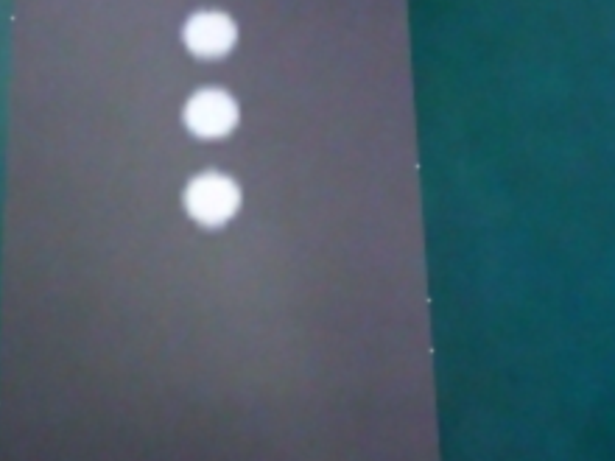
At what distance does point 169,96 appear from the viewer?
99 millimetres

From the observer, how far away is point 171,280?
94 millimetres

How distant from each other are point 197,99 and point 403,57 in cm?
1.8

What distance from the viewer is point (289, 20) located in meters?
0.102

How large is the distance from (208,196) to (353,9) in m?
0.022

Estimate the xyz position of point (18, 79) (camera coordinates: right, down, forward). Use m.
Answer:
(-0.025, -0.013, 0.099)

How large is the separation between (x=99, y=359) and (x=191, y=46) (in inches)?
1.13

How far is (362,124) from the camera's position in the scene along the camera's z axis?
0.326ft

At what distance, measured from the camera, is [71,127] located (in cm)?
9.8

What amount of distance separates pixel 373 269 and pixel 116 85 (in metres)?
0.027

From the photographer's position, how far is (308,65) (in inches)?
3.98

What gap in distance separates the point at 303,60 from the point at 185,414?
0.033m

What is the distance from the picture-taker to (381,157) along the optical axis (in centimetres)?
9.8

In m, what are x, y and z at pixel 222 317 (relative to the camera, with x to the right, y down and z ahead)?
(-0.007, 0.007, 0.093)

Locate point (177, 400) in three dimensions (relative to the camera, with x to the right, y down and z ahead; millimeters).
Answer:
(-10, 13, 91)

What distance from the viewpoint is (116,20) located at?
0.102 m

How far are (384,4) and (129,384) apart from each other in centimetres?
4.0

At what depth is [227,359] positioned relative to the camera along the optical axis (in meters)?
0.092
